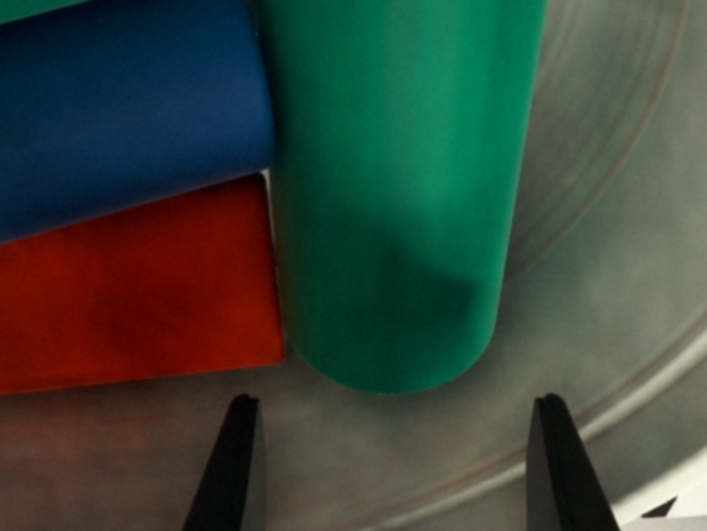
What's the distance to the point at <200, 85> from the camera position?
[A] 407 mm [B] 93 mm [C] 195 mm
[B]
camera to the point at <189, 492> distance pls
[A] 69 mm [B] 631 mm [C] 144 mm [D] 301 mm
[C]
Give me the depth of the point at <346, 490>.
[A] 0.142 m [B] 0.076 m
[A]
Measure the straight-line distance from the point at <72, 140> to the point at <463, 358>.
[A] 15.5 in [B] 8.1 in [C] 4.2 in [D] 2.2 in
[D]
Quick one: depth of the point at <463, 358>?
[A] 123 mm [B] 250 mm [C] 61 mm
[A]
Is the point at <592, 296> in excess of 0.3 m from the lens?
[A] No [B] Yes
[A]
